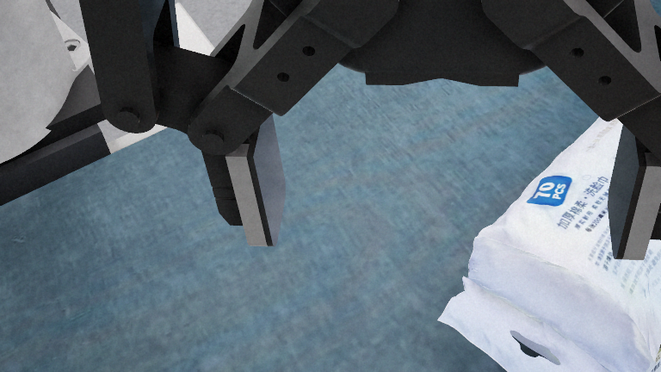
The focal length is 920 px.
Need the farther of the spot at (556, 55) and the spot at (81, 130) from the camera. -> The spot at (81, 130)
Is the spot at (49, 121) set back farther from the camera than the spot at (604, 188)? Write 1 for yes and 0 for no. -> 1
Between the spot at (264, 168) and the spot at (564, 65), which is further from where the shot was taken? -> The spot at (264, 168)
Camera-to-spot at (392, 62) range? -> 18.3 cm
